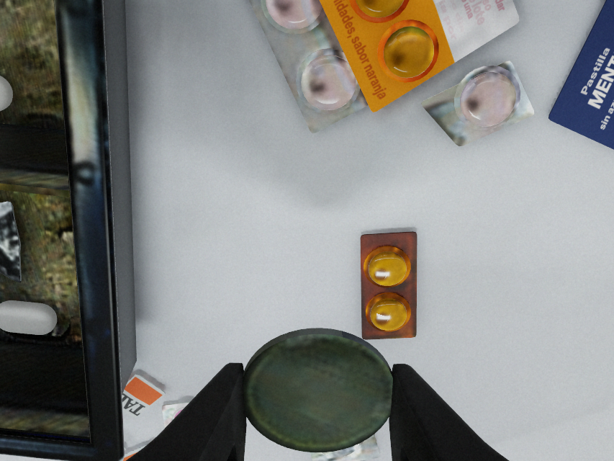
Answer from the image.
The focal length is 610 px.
In this image, which is closer: the pink pill at (500, 88) or the white pill at (39, 312)?

pink pill

which of the dark green disc at (297, 388) and the dark orange blister pack at (391, 266) does the camera see from farther away

dark orange blister pack

Which object, pixel (23, 158) or pixel (57, 27), has more distance to the camera?

pixel (23, 158)

Camera-to-pixel (119, 68) range? In centimetres, please. Round it. Leave out the unit.

13

Where along the depth axis is pixel (279, 41), counting from the camera? In centimetres, please. Round it. Leave out the unit.

13

What distance separates pixel (393, 41) from the camera? In centimetres, please. Round it. Leave out the unit.

13

Please report the distance between the lens and pixel (381, 29). In centimetres, please. Round it. Leave out the unit.

13

